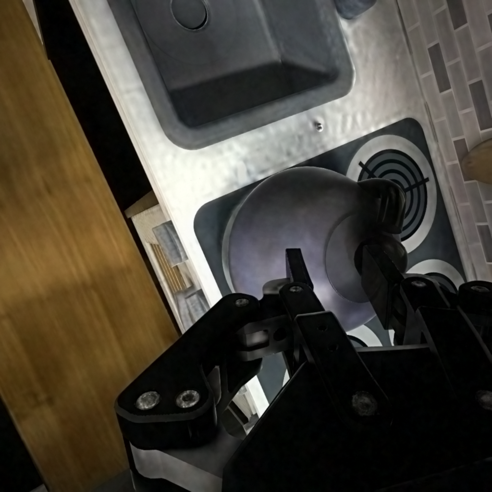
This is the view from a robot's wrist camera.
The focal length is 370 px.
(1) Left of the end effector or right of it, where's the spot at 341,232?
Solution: right
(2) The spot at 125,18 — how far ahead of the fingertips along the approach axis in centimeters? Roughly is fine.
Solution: 13 centimetres
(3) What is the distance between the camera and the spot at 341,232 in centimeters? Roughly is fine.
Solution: 22 centimetres
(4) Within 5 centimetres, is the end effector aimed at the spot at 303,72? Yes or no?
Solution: no
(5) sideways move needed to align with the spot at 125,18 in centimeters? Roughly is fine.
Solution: left: 12 centimetres
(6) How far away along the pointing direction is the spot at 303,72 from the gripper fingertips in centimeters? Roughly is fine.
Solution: 24 centimetres
